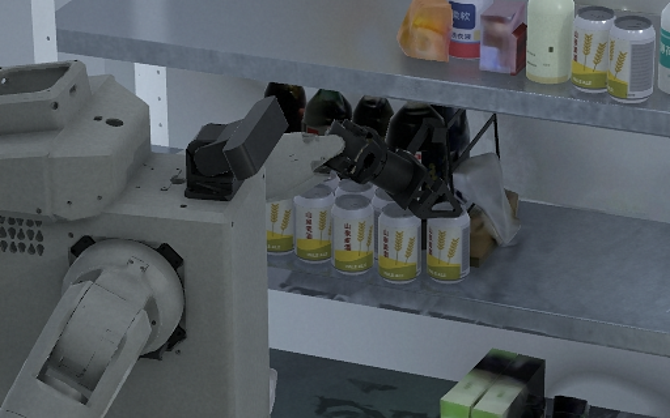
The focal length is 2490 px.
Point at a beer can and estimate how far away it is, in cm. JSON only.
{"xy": [454, 242], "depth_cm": 383.7}
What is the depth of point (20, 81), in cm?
328.2
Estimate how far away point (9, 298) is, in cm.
324.6
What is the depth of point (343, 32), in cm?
388.2
